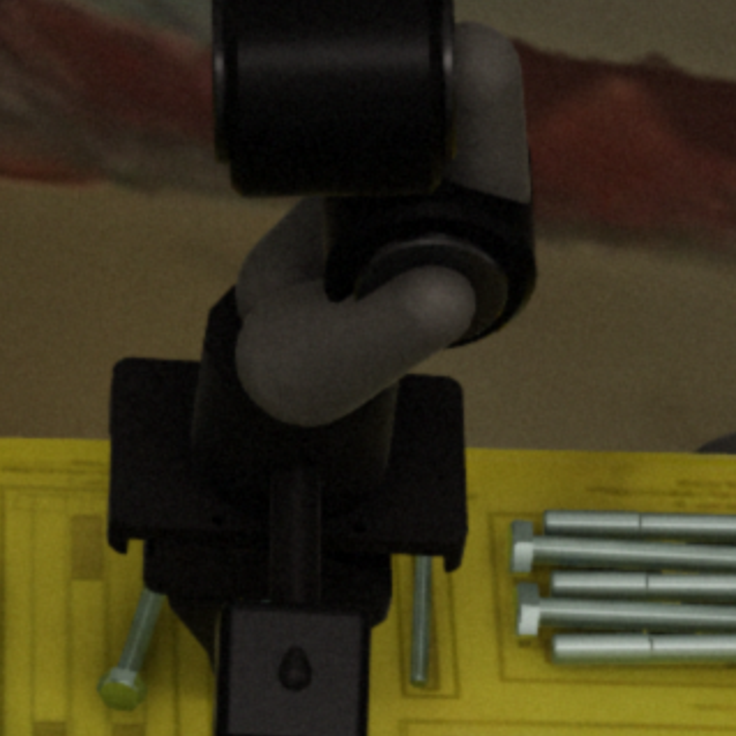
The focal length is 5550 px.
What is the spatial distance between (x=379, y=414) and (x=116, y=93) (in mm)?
1339

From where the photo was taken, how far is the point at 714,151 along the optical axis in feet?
9.495

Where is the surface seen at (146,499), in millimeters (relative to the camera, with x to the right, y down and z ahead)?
(-63, 37, 1572)

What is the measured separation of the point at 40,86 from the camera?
2.875 meters

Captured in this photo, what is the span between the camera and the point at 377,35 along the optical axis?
4.763 feet

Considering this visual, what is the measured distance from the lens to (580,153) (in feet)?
9.457

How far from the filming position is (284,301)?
1.530 m

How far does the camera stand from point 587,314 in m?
2.803

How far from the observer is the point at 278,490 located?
5.087ft

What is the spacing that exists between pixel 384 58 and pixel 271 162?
0.041 metres

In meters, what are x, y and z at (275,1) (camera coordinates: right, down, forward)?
(-0.024, -0.096, 1.456)

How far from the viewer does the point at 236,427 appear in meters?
1.552

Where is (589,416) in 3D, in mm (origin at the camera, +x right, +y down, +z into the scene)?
(110, 24, 2755)

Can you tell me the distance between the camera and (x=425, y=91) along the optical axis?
1451 millimetres

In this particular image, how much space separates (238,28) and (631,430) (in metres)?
1.315
